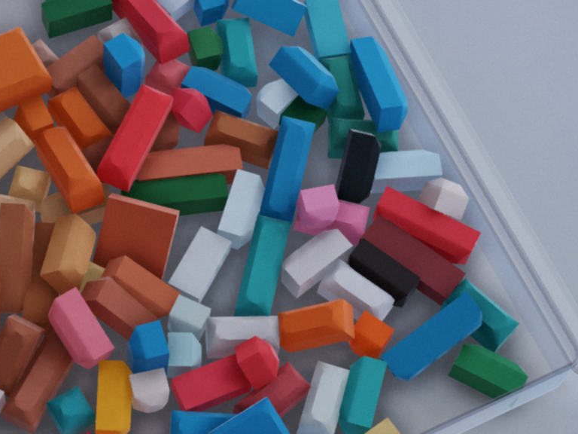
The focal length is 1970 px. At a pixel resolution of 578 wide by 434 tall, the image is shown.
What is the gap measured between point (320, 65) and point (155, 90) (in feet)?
0.117

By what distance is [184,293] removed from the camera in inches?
15.35

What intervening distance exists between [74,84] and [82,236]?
1.44 inches

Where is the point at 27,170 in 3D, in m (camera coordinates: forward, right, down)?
(0.395, -0.053, -0.009)

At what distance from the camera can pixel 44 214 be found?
1.285 ft

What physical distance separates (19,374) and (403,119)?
0.095 m

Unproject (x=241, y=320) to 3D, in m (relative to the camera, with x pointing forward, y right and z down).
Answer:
(0.387, -0.009, 0.020)

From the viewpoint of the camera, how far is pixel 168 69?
407 millimetres

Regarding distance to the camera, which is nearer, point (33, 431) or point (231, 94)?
point (33, 431)

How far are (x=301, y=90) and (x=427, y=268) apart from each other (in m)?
0.045

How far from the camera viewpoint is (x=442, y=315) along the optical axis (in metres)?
0.387

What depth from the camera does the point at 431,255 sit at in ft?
1.304

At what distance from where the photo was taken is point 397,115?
1.326 ft

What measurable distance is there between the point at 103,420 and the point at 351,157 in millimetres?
74

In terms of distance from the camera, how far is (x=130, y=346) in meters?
0.376

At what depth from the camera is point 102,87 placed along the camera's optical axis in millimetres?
404

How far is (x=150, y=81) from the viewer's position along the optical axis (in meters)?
0.409

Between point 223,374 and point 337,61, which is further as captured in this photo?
point 337,61

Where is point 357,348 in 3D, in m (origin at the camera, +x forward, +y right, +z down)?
(0.389, 0.013, 0.026)

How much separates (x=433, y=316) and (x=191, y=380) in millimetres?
49
